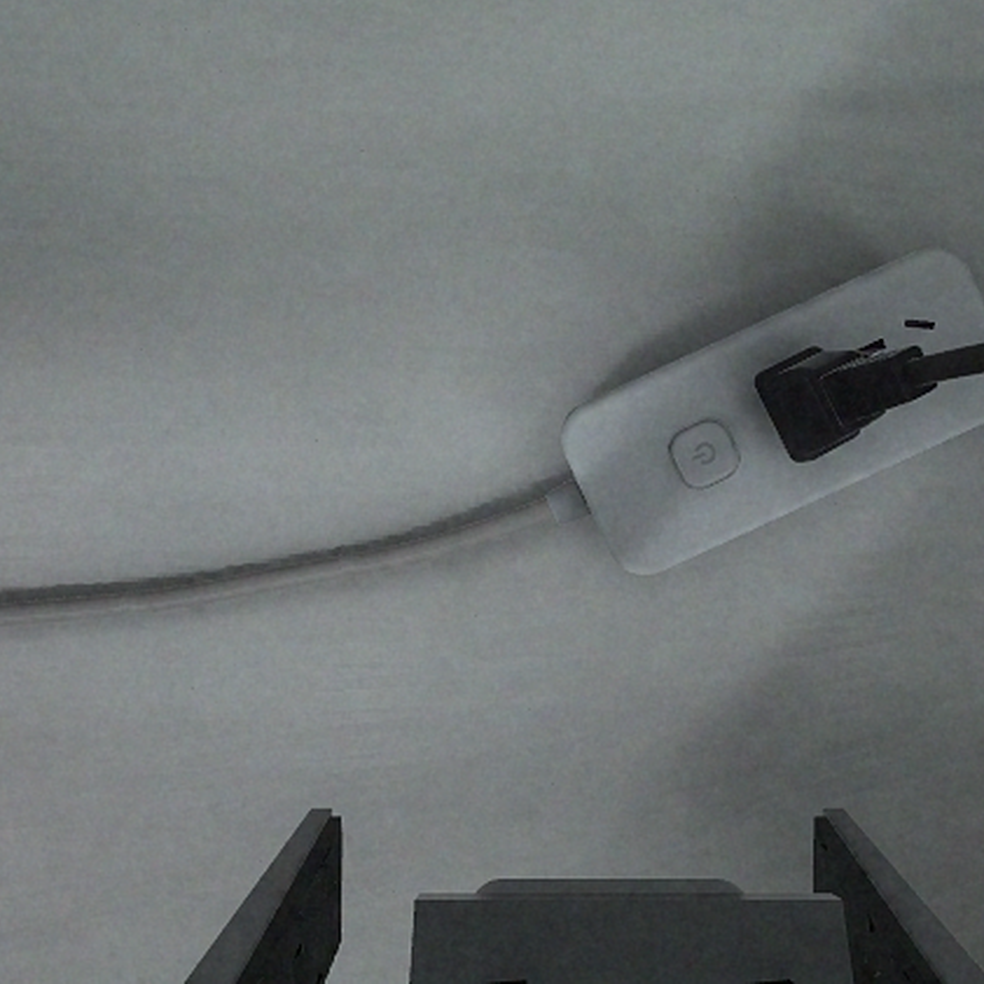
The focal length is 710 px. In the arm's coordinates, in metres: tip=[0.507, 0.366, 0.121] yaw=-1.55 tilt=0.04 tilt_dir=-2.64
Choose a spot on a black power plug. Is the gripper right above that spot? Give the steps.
Black power plug: at (830, 384)
Spot straight below the gripper: (562, 687)
Offset right in the image ≈ 0.059 m
Offset up in the image ≈ 0.092 m
Image right, in the arm's axes = (cos(yaw), sin(yaw)) = (cos(-1.55), sin(-1.55)) = (0.021, -1.000)
Image up, in the arm's axes = (-sin(yaw), cos(yaw)) = (1.000, 0.021)
Move = offset right × image right + offset up × image up = 0.059 × (0.021, -1.000) + 0.092 × (1.000, 0.021) = (0.093, -0.057) m
Goal = tip + move = (0.507, 0.366) + (0.093, -0.057) = (0.600, 0.309) m
Length of the move = √(0.093² + (-0.057)²) = 0.109 m
Lined up (within 0.02 m)? 0.109 ≥ 0.02, so no
